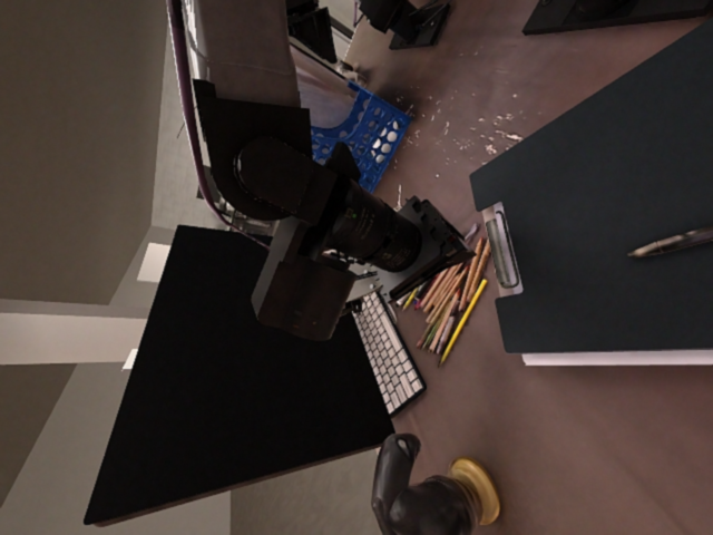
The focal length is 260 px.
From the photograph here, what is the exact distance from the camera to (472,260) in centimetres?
41.4

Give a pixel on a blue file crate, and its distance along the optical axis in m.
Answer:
[374, 167], 0.723 m

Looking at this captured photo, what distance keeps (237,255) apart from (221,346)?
24.5cm

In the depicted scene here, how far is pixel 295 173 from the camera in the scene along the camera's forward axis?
14.4 centimetres

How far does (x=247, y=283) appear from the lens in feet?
1.842

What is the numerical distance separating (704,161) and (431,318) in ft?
1.142

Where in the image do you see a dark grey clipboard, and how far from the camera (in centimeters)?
(579, 175), 25.0 centimeters

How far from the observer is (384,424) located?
17.34 inches

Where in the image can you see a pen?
[651, 250]

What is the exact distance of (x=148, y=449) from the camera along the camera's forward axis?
312mm

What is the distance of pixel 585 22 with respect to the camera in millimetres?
323

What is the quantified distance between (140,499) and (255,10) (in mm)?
452

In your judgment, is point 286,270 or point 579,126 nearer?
point 286,270

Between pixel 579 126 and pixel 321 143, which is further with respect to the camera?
pixel 321 143

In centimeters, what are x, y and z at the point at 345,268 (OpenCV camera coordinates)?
(-0.9, 0.0, 21.0)

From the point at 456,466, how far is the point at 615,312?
31.1 centimetres

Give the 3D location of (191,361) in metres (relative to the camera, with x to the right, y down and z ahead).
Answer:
(-0.258, 0.147, 0.402)

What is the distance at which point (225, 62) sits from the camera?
131mm

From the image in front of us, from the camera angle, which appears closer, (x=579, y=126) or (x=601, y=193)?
(x=601, y=193)

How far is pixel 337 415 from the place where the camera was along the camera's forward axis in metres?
0.422
